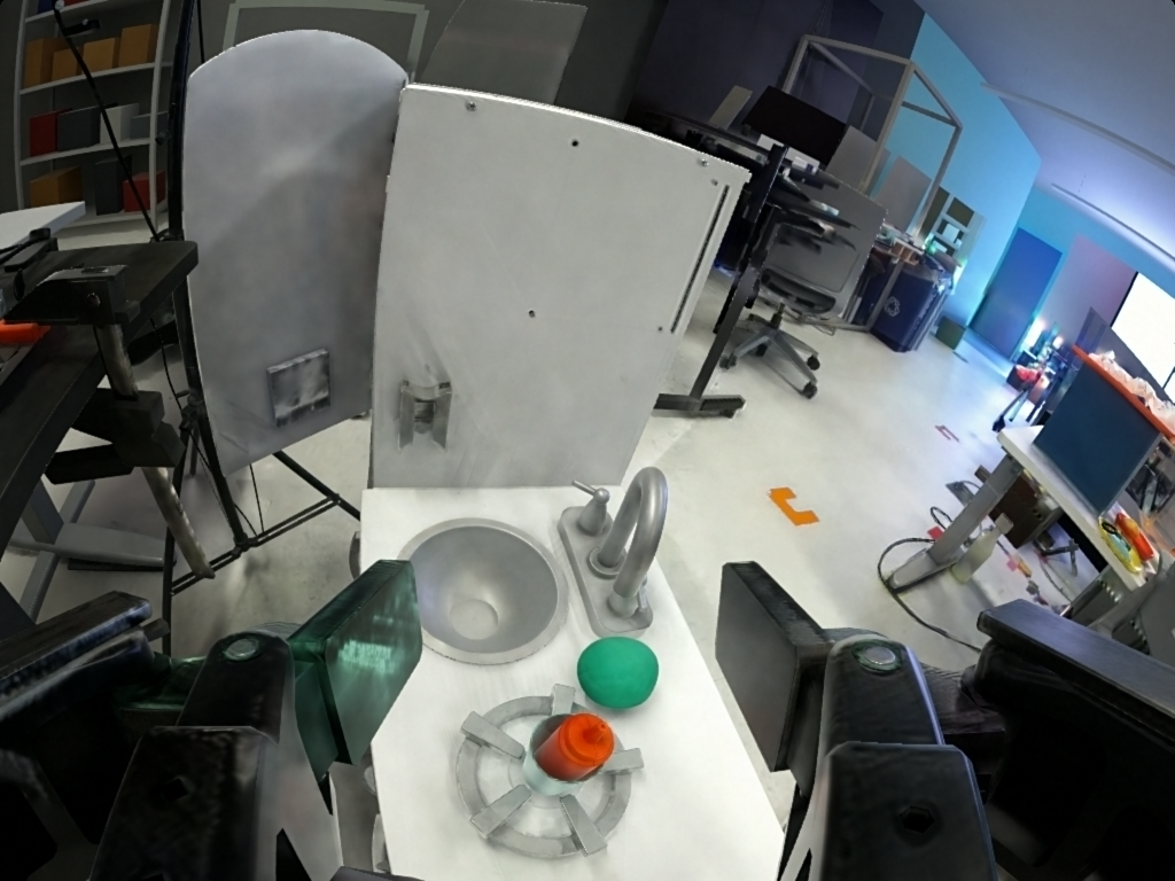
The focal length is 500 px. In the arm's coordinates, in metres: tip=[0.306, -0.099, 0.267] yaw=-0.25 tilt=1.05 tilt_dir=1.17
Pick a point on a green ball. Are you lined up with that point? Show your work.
Green ball: at (620, 683)
Going straight down, the gripper lands at: (467, 819)
Gap right in the picture ≈ 0.097 m
Gap up in the picture ≈ 0.107 m
Picture right, in the arm's axes = (cos(yaw), sin(yaw)) = (cos(-0.25), sin(-0.25)) = (0.969, -0.247)
Picture up, in the arm's axes = (-sin(yaw), cos(yaw)) = (0.247, 0.969)
Move = gap right × picture right + gap up × picture up = 0.097 × (0.969, -0.247) + 0.107 × (0.247, 0.969) = (0.120, 0.080) m
New position = tip + move = (0.306, -0.099) + (0.120, 0.080) = (0.426, -0.019) m
Length of the move = √(0.120² + 0.080²) = 0.144 m
Lined up (within 0.02 m)? 0.144 ≥ 0.02, so no
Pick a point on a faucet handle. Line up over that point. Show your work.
Faucet handle: at (596, 512)
Going straight down, the gripper lands at: (467, 819)
Gap right in the picture ≈ 0.082 m
Gap up in the picture ≈ 0.292 m
Picture right, in the arm's axes = (cos(yaw), sin(yaw)) = (cos(-0.25), sin(-0.25)) = (0.969, -0.247)
Picture up, in the arm's axes = (-sin(yaw), cos(yaw)) = (0.247, 0.969)
Move = gap right × picture right + gap up × picture up = 0.082 × (0.969, -0.247) + 0.292 × (0.247, 0.969) = (0.152, 0.263) m
New position = tip + move = (0.306, -0.099) + (0.152, 0.263) = (0.458, 0.164) m
Length of the move = √(0.152² + 0.263²) = 0.304 m
Lined up before the move (within 0.02 m)? 0.304 ≥ 0.02, so no
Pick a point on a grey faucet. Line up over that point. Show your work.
Grey faucet: at (650, 492)
Going straight down, the gripper lands at: (467, 819)
Gap right in the picture ≈ 0.088 m
Gap up in the picture ≈ 0.203 m
Picture right, in the arm's axes = (cos(yaw), sin(yaw)) = (cos(-0.25), sin(-0.25)) = (0.969, -0.247)
Picture up, in the arm's axes = (-sin(yaw), cos(yaw)) = (0.247, 0.969)
Move = gap right × picture right + gap up × picture up = 0.088 × (0.969, -0.247) + 0.203 × (0.247, 0.969) = (0.135, 0.175) m
New position = tip + move = (0.306, -0.099) + (0.135, 0.175) = (0.441, 0.076) m
Length of the move = √(0.135² + 0.175²) = 0.221 m
Lined up before the move (within 0.02 m)? 0.221 ≥ 0.02, so no
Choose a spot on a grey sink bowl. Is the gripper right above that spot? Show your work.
Grey sink bowl: at (484, 608)
Going straight down, the gripper lands at: (467, 819)
Gap right in the picture ≈ -0.006 m, ignoring height (the point only appears right of the landing spot because of the viewpoint)
Gap up in the picture ≈ 0.227 m
Picture right, in the arm's axes = (cos(yaw), sin(yaw)) = (cos(-0.25), sin(-0.25)) = (0.969, -0.247)
Picture up, in the arm's axes = (-sin(yaw), cos(yaw)) = (0.247, 0.969)
Move = gap right × picture right + gap up × picture up = -0.006 × (0.969, -0.247) + 0.227 × (0.247, 0.969) = (0.050, 0.221) m
New position = tip + move = (0.306, -0.099) + (0.050, 0.221) = (0.356, 0.122) m
Length of the move = √(0.050² + 0.221²) = 0.227 m
Lined up (within 0.02 m)? 0.227 ≥ 0.02, so no
